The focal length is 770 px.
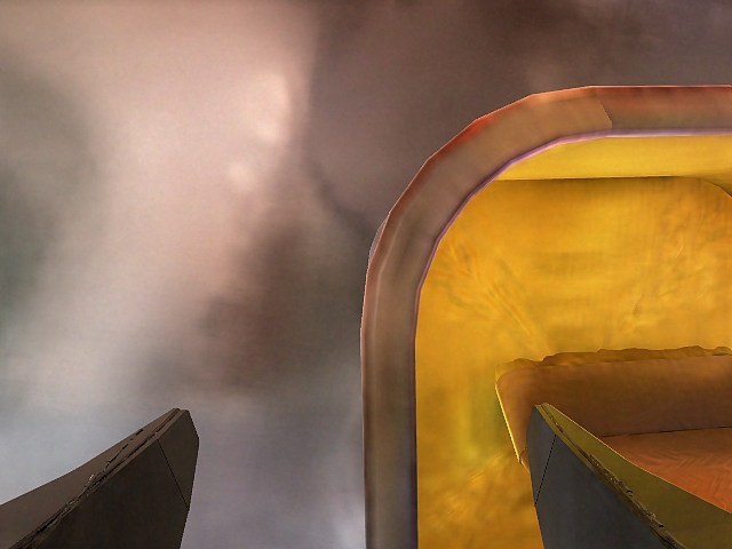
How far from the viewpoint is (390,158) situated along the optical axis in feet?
0.724

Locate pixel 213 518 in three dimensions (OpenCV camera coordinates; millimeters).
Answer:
(-45, 71, 225)

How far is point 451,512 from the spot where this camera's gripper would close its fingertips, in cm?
7.6

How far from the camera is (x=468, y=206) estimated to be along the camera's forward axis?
192 mm

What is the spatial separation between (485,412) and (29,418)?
0.125 metres

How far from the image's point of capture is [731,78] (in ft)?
0.768

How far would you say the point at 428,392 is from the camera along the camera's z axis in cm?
19.7

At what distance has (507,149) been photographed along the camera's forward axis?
0.116 m

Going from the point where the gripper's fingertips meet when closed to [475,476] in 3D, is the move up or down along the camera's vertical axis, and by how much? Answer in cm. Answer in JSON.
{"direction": "down", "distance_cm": 3.0}

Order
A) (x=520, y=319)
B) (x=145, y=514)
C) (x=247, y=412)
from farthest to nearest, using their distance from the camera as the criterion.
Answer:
(x=247, y=412) → (x=520, y=319) → (x=145, y=514)

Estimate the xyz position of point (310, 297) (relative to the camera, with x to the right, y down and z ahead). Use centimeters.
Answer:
(-1.6, 0.7, 22.2)

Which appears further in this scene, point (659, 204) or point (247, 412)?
point (247, 412)

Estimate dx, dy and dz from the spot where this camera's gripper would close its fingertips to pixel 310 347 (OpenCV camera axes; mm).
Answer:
(-14, -2, 81)

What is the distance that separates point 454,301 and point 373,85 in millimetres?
67

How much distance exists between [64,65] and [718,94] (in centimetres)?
16.1

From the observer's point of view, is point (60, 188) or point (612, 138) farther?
point (60, 188)

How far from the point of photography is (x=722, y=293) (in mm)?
207

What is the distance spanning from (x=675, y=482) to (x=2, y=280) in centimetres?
17.8

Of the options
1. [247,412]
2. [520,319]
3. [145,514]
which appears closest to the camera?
[145,514]

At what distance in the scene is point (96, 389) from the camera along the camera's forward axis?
21.6 centimetres

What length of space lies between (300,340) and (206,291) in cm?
3.0

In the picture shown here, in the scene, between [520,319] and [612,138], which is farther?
[520,319]

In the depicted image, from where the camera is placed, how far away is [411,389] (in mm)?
118

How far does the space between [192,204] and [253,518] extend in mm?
94

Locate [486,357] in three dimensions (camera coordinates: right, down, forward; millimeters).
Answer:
(31, 21, 199)

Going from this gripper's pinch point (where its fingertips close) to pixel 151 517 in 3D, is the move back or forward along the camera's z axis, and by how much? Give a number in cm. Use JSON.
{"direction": "back", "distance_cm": 1.9}

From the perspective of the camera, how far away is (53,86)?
0.671 ft
